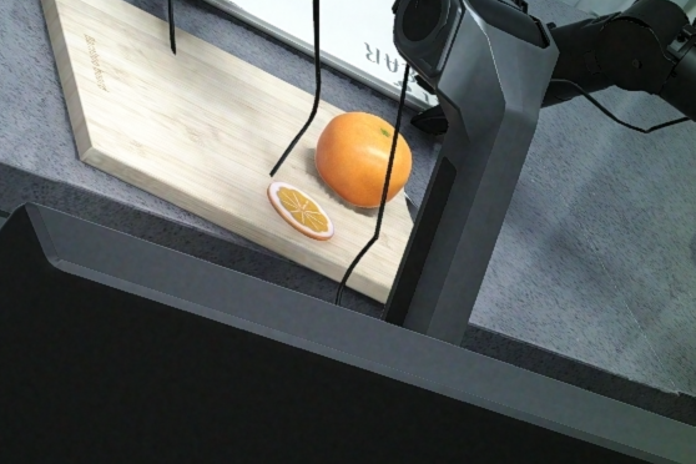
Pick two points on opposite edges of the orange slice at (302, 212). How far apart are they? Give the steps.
Physical span ≈ 5.9 cm
Endpoints: (272, 182), (328, 239)
Span in the image = sqrt((328 - 272)^2 + (239 - 182)^2) = 80 px
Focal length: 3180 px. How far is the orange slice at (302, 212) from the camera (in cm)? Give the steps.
Distance from the camera = focal length * physical span / span in the image = 3180 * 5.9 / 80 = 234.5 cm
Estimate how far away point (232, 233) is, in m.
2.239
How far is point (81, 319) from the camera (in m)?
1.014
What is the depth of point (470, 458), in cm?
112.4
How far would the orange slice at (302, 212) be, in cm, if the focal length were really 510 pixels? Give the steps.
Distance from the camera = focal length * physical span / span in the image = 510 * 5.9 / 80 = 37.6 cm
